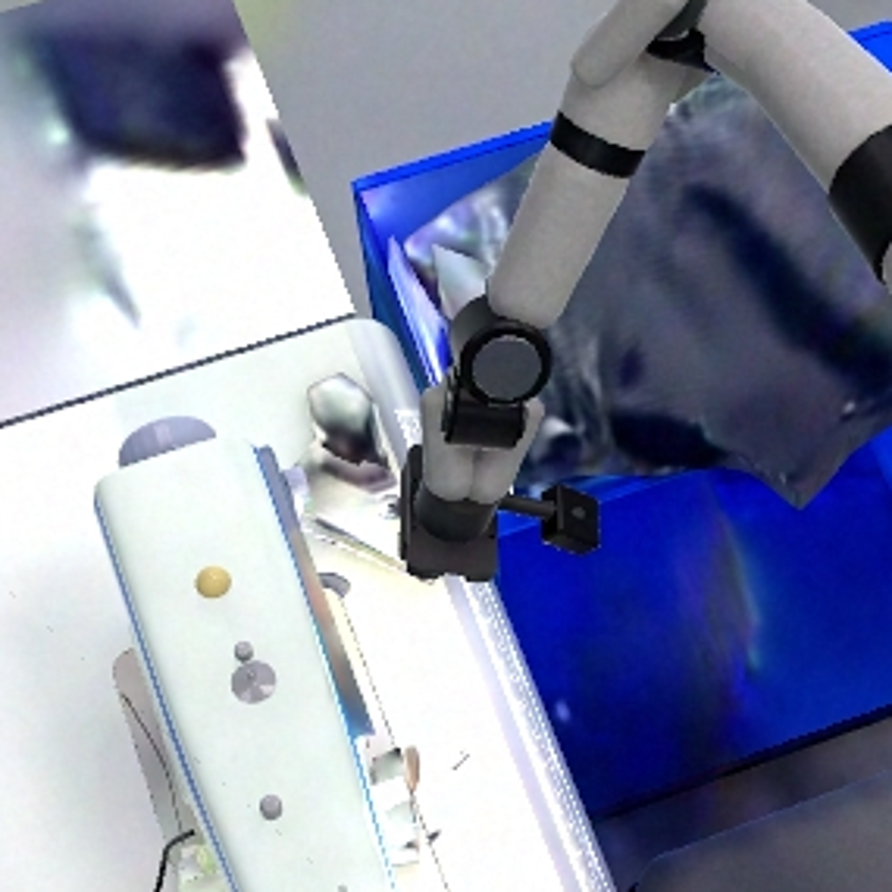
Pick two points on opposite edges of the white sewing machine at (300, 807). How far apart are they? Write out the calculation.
Actual size ≈ 11.2 cm
Edges: (206, 843), (369, 782)
Size in the image = √((369 - 206)² + (843 - 782)²) = 174 px
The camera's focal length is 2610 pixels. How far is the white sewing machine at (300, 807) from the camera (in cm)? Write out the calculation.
Depth = focal length × actual size / size in the image = 2610 × 11.2 / 174 = 168.0 cm
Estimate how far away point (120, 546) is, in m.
1.774
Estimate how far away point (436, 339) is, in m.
2.154
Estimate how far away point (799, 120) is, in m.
1.567
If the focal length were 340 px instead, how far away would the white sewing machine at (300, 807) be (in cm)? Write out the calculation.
Depth = focal length × actual size / size in the image = 340 × 11.2 / 174 = 21.9 cm
